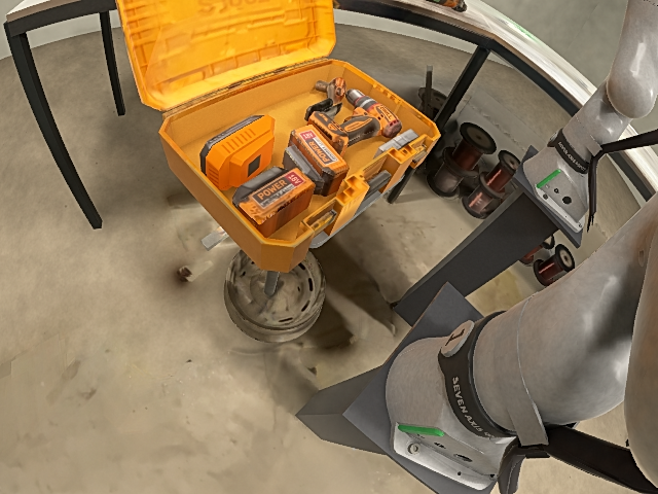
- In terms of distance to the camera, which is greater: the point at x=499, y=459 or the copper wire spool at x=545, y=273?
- the copper wire spool at x=545, y=273
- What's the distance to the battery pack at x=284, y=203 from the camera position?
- roughly 45.2cm
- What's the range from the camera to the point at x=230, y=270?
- roughly 115.3cm
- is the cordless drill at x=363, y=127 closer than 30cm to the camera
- nope
